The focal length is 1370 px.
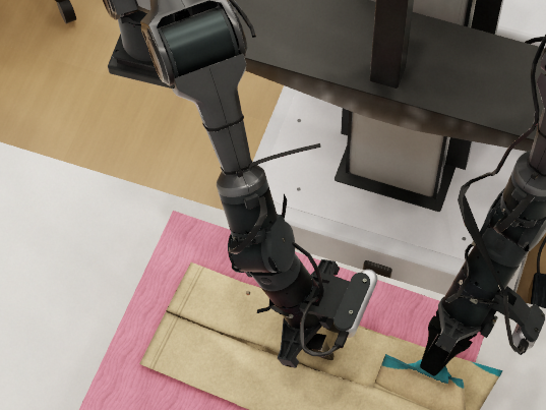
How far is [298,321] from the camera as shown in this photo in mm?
1664

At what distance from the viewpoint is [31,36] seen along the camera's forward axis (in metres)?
3.001

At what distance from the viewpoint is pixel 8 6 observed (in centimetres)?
303.9

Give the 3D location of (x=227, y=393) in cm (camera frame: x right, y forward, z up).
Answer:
(-5.8, 172.8, -23.7)

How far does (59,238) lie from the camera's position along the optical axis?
192.8 centimetres

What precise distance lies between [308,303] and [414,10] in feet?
1.647

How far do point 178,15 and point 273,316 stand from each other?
436 millimetres

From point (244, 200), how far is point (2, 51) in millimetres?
1594

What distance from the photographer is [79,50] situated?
2.981 m

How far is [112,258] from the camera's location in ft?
6.270

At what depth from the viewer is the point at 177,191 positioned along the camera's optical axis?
2812 mm

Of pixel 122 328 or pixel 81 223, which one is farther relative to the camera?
pixel 81 223

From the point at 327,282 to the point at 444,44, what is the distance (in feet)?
1.386

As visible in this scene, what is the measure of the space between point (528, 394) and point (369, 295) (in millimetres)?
311

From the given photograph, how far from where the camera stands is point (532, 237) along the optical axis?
1548mm

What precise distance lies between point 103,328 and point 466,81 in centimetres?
59.1

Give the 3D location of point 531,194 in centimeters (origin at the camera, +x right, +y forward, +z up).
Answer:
(28.0, 149.5, 1.1)

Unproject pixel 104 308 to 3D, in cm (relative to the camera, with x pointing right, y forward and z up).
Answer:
(-23.1, 187.5, -14.2)

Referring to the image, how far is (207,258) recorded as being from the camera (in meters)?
1.827
